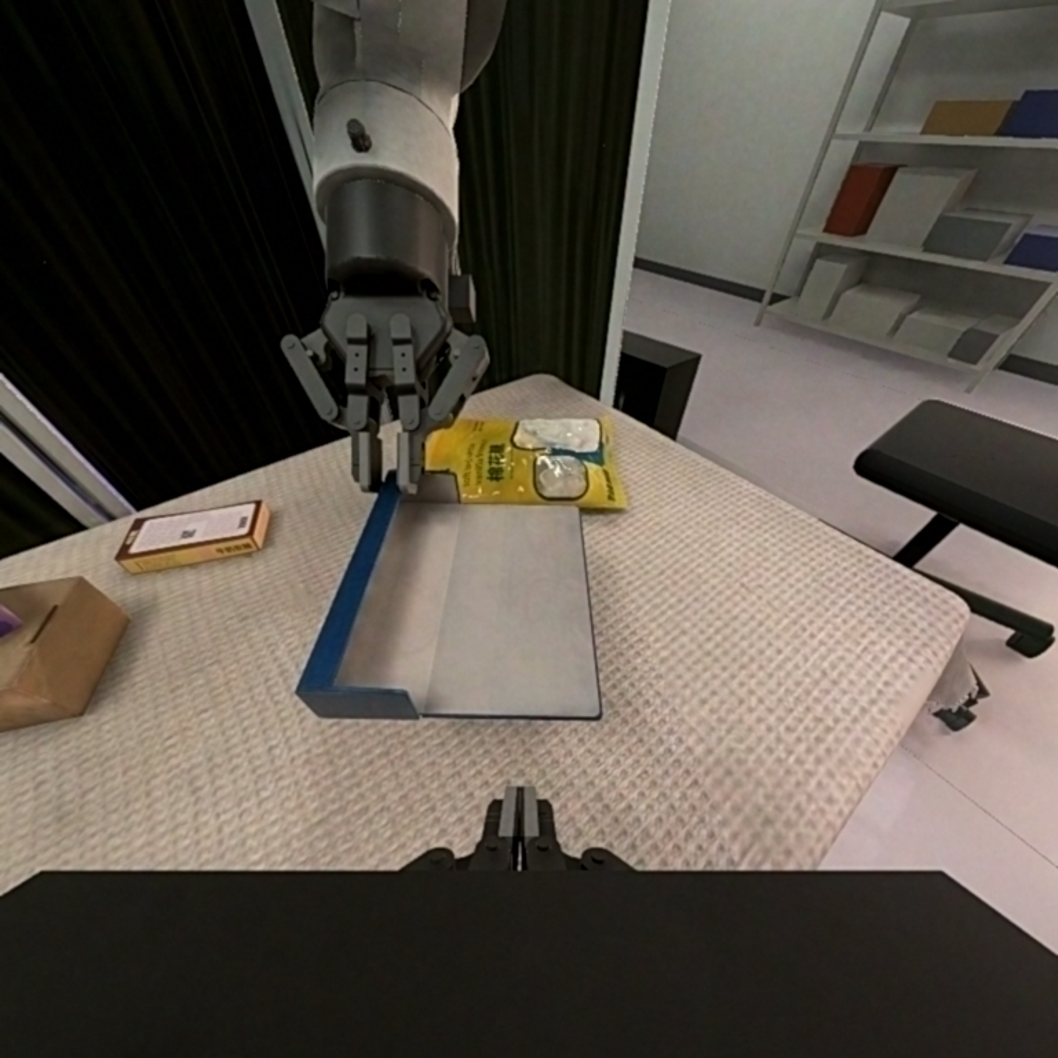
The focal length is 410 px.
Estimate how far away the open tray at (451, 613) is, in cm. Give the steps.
Physical size ≈ 14.2 cm
Edge pixels: (336, 594), (589, 595)
Apparent size = √((589 - 336)² + (595 - 594)²) = 253 px
Distance from the camera = focal length · physical size / apparent size = 410 · 14.2 / 253 = 23.0 cm
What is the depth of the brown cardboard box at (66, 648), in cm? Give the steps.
Physical size ≈ 10.1 cm
Edge pixels: (66, 577), (66, 718)
Apparent size = 718 - 577 = 141 px
Distance from the camera = focal length · physical size / apparent size = 410 · 10.1 / 141 = 29.4 cm
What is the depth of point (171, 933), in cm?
3.4
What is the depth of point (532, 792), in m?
0.175
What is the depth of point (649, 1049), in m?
0.025
